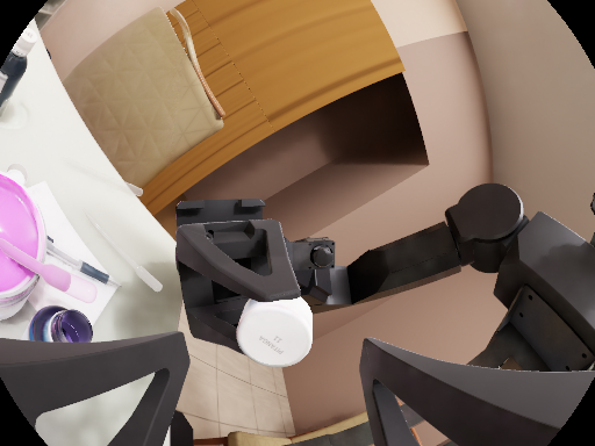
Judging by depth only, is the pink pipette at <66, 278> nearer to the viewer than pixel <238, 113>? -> yes
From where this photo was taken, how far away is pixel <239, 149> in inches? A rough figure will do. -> 47
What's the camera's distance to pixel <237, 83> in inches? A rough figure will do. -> 41
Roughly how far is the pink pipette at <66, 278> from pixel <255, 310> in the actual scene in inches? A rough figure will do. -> 5
